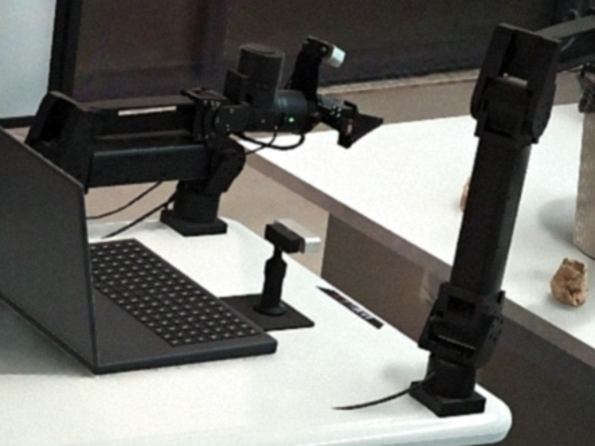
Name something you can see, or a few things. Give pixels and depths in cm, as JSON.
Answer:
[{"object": "laptop", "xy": [62, 290], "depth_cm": 393.7}]

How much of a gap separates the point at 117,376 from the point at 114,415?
11.9cm

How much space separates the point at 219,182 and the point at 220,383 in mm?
523

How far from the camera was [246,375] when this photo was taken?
400.1 centimetres

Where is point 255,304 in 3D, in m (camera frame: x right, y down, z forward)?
(-0.053, 0.103, 4.206)

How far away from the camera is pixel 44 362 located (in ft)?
12.96

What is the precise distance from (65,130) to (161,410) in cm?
53.2

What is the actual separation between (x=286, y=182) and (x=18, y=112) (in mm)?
504

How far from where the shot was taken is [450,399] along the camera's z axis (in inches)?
156.48

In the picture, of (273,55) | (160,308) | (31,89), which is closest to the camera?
(160,308)

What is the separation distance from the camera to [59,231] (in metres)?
3.89

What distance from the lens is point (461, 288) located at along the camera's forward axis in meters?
3.97

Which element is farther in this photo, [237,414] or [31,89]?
[31,89]

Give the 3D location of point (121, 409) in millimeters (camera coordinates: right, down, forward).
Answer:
(-203, 215, 3847)

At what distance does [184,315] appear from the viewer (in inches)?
161.52

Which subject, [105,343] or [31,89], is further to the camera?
[31,89]

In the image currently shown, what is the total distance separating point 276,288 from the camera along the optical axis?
418.6 cm

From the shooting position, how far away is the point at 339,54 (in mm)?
4483
